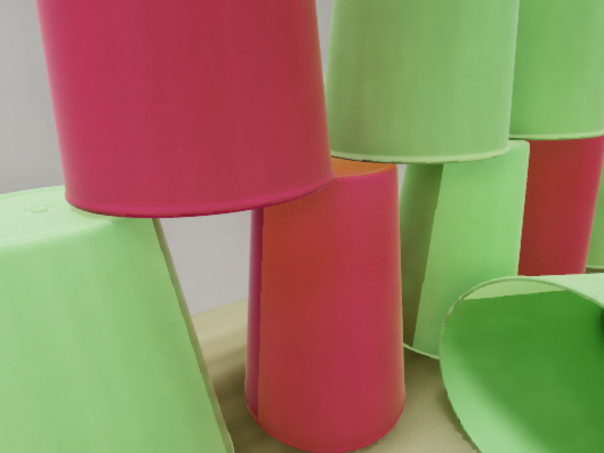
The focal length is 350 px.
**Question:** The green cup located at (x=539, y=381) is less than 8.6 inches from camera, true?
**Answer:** Yes.

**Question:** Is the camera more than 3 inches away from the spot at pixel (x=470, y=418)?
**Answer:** Yes.

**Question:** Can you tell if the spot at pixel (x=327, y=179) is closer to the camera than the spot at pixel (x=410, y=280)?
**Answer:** Yes.

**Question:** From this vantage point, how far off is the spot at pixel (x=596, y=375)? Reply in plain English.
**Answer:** The spot at pixel (x=596, y=375) has a depth from the camera of 5.2 inches.

